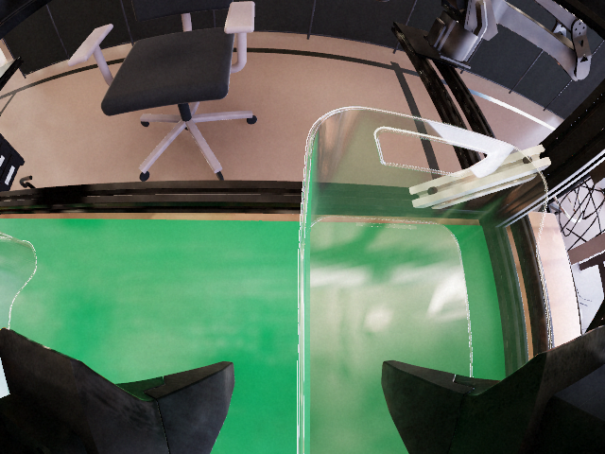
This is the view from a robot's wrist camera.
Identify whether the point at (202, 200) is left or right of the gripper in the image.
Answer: left
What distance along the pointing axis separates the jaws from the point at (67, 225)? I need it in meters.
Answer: ~0.085 m
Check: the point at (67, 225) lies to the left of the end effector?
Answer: yes
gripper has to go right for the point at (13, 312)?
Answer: no
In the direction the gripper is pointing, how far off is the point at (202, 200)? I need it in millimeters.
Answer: ~92 mm
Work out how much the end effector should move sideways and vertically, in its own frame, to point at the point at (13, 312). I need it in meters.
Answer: left: 0.277 m / down: 0.018 m
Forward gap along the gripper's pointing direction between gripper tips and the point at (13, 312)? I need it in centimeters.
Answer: ~5.1 cm
